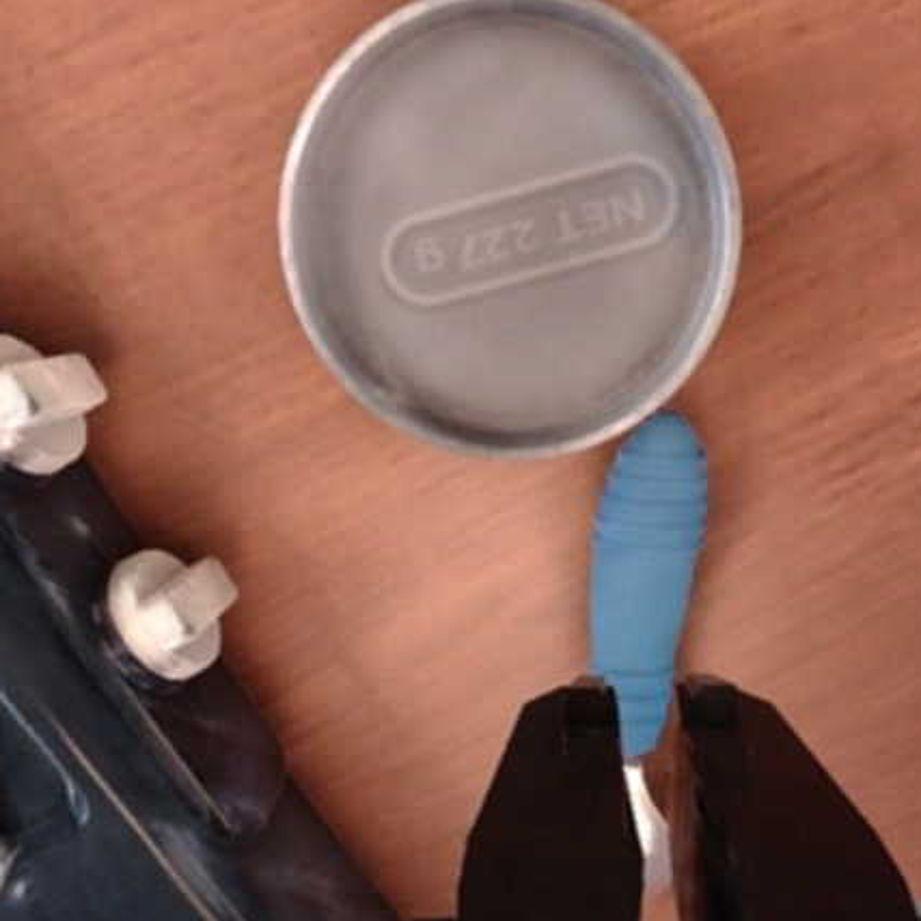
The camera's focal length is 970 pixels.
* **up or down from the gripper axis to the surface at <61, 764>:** Down.
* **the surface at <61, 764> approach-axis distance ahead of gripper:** 4.7 cm.
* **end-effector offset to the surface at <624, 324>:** 0.1 cm to the left / 5.1 cm up / 4.3 cm forward.
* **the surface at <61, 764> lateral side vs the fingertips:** Left.
